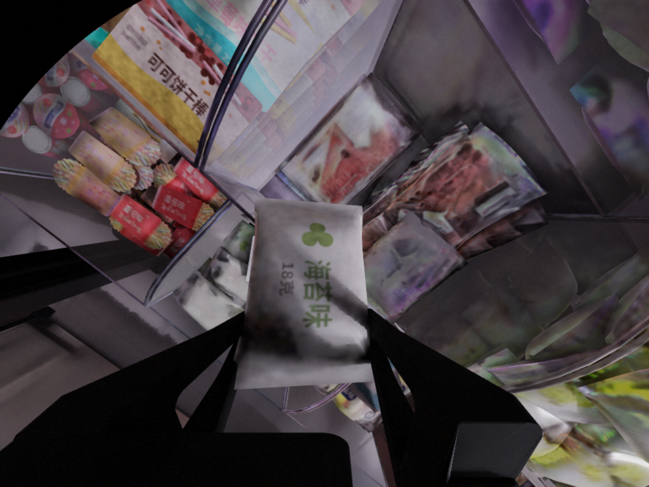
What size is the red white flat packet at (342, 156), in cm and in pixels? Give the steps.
Actual size ≈ 17.7 cm
Endpoints: (305, 194), (398, 101)
Apparent size = sqrt((398 - 305)^2 + (194 - 101)^2) = 132 px
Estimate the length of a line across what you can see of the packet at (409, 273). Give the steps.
Actual size ≈ 10.1 cm
Endpoints: (379, 238), (428, 294)
Apparent size = sqrt((428 - 379)^2 + (294 - 238)^2) = 74 px
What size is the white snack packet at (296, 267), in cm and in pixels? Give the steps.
Actual size ≈ 11.1 cm
Endpoints: (293, 200), (304, 385)
Apparent size = sqrt((304 - 293)^2 + (385 - 200)^2) = 185 px
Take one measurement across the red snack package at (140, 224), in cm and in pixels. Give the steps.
Actual size ≈ 5.8 cm
Endpoints: (133, 235), (151, 211)
Apparent size = sqrt((151 - 133)^2 + (235 - 211)^2) = 30 px
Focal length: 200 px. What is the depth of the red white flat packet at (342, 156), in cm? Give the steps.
Depth = focal length * actual size / apparent size = 200 * 17.7 / 132 = 26.8 cm
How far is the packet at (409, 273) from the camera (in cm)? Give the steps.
Depth = focal length * actual size / apparent size = 200 * 10.1 / 74 = 27.3 cm
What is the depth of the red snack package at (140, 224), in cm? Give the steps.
Depth = focal length * actual size / apparent size = 200 * 5.8 / 30 = 38.7 cm
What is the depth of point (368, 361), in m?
0.109
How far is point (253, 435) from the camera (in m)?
0.041
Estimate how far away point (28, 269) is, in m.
0.446
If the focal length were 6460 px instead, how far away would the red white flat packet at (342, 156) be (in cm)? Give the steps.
Depth = focal length * actual size / apparent size = 6460 * 17.7 / 132 = 866.2 cm
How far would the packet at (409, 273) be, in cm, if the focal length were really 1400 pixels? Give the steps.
Depth = focal length * actual size / apparent size = 1400 * 10.1 / 74 = 191.1 cm
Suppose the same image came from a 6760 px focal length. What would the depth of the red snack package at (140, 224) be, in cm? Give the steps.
Depth = focal length * actual size / apparent size = 6760 * 5.8 / 30 = 1306.9 cm
